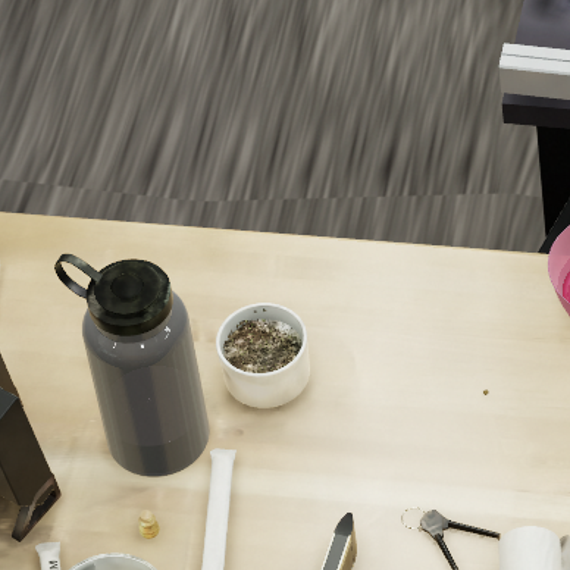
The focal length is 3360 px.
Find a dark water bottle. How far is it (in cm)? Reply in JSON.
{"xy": [175, 423], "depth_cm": 288.0}
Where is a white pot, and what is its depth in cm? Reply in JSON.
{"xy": [278, 384], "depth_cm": 293.7}
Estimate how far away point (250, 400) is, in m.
2.958
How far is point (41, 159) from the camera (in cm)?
445.1
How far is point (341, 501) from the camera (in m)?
2.902
